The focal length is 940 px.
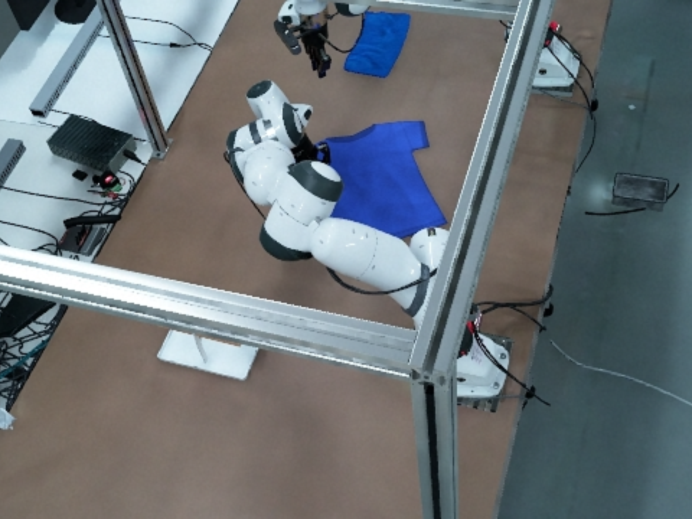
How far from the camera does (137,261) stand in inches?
100.34

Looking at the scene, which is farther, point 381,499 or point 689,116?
point 689,116

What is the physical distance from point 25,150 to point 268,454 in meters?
1.340

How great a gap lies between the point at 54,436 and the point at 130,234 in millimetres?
626

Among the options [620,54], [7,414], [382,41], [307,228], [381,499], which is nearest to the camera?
[307,228]

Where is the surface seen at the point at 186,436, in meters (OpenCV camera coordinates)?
(-0.379, 0.420, 2.214)

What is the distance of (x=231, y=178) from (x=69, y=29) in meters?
0.986

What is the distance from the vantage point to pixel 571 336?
3.133 meters

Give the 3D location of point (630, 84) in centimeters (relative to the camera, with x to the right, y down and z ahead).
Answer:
(113.7, -70.0, 379.9)

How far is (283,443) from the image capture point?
85.79 inches

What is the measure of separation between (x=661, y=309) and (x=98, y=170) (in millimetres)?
1877

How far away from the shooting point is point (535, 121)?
106.65 inches

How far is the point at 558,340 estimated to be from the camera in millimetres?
3128

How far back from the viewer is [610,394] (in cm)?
299.4

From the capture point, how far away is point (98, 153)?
2.747m

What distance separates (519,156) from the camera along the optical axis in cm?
263.6

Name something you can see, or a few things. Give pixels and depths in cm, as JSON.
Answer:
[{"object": "blue towel", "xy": [384, 36], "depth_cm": 299.1}, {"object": "floor box", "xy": [640, 192], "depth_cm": 346.2}]

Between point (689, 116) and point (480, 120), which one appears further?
point (689, 116)
